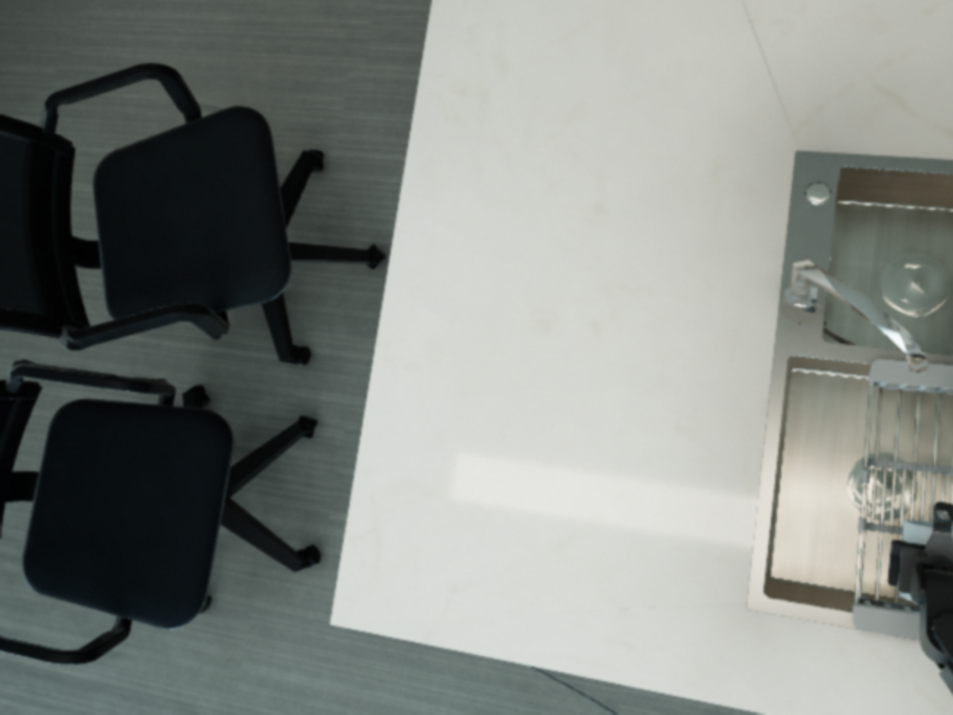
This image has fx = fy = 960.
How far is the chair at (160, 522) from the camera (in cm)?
206.3
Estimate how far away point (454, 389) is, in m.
1.669
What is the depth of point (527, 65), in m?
1.737
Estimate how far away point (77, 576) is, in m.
2.116
